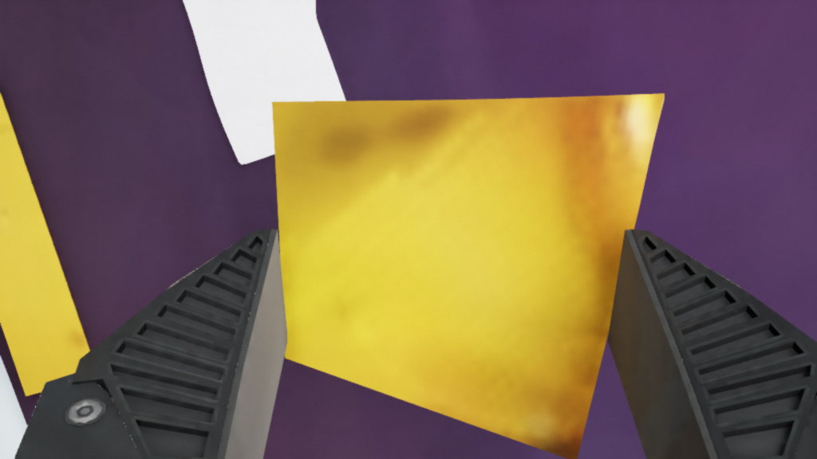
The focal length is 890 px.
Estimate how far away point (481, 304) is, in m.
0.181
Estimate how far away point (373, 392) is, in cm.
29.7
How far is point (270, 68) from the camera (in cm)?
28.3
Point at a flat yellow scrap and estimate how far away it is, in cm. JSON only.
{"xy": [473, 207], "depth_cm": 17.8}
